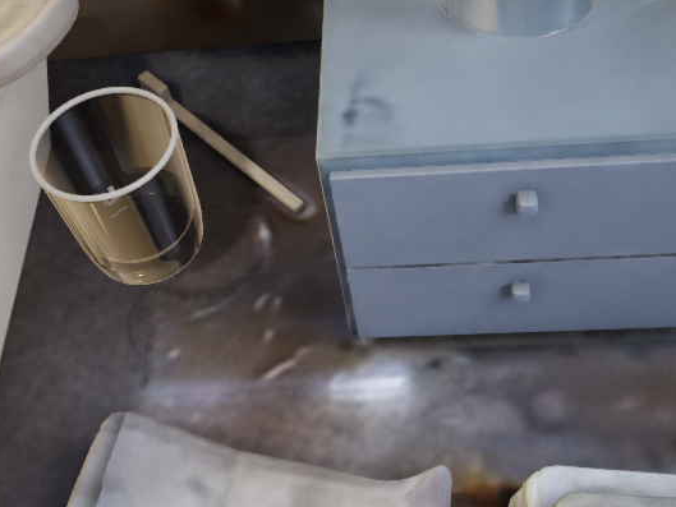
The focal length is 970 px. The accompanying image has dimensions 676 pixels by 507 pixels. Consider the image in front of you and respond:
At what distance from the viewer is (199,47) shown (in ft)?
2.088

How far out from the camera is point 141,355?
1.656 feet

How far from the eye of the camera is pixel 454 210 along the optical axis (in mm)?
400

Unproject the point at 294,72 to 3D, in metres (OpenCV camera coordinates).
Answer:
(-0.027, -0.115, 0.616)

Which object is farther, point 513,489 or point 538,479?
point 513,489

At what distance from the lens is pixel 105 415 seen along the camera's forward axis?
1.596ft

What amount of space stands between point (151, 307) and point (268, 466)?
5.33 inches

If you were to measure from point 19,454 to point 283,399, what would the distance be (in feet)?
0.438

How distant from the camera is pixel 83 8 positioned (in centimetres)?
61.1

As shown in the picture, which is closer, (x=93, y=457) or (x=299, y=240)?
(x=93, y=457)

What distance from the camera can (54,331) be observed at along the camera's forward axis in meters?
0.520

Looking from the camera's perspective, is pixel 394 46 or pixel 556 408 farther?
pixel 556 408

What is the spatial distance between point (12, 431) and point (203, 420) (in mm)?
99

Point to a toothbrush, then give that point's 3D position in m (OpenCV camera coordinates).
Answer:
(183,114), at (-0.095, -0.085, 0.597)

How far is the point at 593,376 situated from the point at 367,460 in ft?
0.383

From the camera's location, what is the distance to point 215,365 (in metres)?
0.496

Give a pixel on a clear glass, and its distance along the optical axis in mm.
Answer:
[122, 206], 467 mm

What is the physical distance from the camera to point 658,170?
1.237ft

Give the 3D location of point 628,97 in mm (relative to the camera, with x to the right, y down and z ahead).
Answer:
(114, -61, 385)
